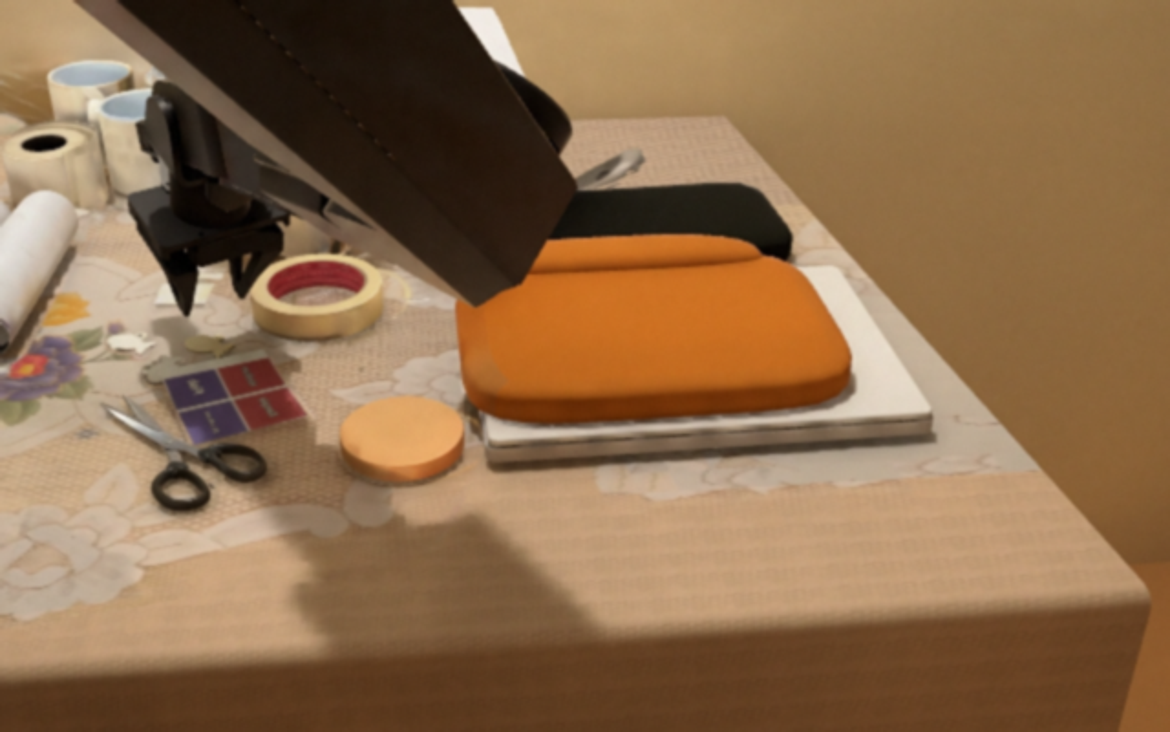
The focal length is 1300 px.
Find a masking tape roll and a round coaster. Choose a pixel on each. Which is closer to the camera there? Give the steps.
Masking tape roll: pixel (324, 269), depth ≈ 112.5 cm
Round coaster: pixel (399, 434), depth ≈ 92.0 cm
Compare the depths: 92.0 < 112.5
Closer to the camera: round coaster
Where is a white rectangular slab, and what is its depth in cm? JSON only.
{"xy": [860, 412], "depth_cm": 94.0}
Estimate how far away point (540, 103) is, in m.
0.639
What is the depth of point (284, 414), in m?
0.960
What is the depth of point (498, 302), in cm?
100.6
